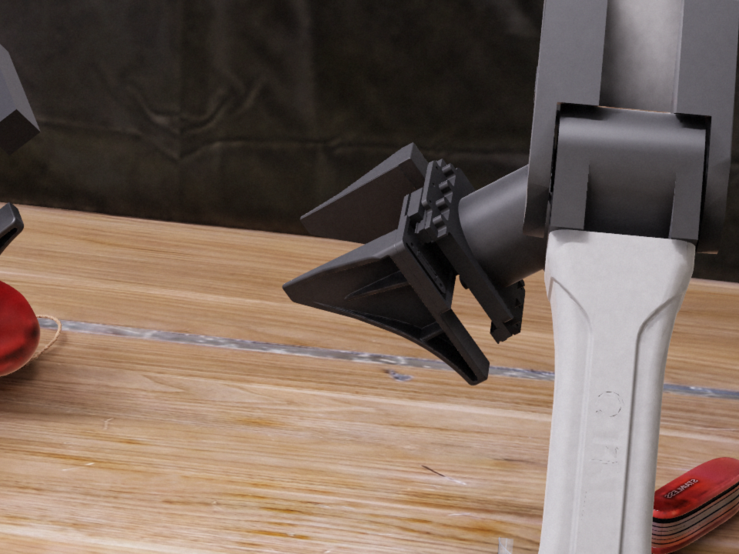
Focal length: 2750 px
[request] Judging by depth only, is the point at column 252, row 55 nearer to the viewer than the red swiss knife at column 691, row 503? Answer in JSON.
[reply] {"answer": false}
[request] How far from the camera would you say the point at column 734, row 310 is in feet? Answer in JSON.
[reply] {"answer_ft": 6.9}
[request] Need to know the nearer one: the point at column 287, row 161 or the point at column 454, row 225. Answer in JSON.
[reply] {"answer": "point at column 454, row 225"}
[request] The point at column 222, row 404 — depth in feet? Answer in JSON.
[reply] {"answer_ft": 6.1}
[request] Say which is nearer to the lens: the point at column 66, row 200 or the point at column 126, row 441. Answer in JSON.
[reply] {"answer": "point at column 126, row 441"}
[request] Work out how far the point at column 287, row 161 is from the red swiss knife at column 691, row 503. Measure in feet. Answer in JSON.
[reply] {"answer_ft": 2.0}
